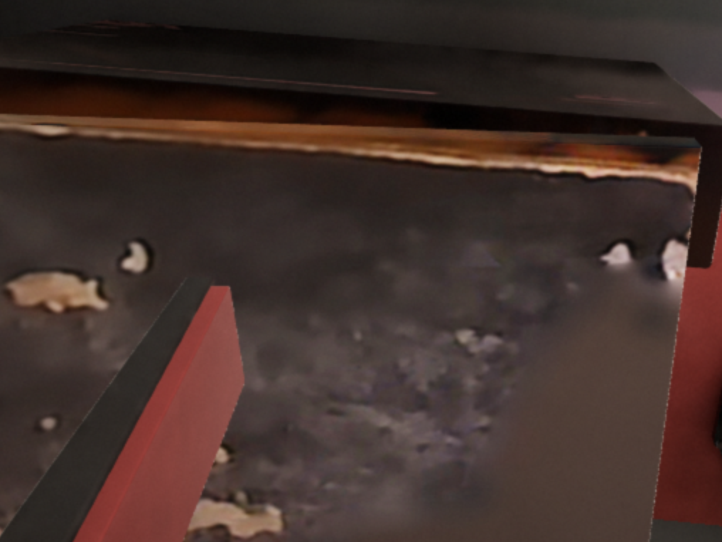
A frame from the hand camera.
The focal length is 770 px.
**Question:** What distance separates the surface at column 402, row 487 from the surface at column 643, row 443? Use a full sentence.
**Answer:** The real-world distance between the surface at column 402, row 487 and the surface at column 643, row 443 is approximately 18.3 cm.

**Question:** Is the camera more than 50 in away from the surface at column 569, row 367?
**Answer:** No

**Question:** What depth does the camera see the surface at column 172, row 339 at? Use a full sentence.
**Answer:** The depth of the surface at column 172, row 339 is 12.2 cm.

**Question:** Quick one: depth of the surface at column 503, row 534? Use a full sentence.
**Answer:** The camera is separated from the surface at column 503, row 534 by 60.9 cm.

